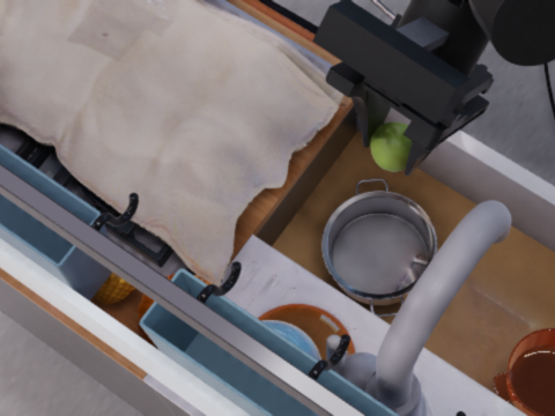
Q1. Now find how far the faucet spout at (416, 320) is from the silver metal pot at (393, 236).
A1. roughly 33.2 centimetres

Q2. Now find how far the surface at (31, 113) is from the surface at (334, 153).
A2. roughly 26.1 centimetres

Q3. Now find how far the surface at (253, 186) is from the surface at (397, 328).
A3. roughly 24.9 centimetres

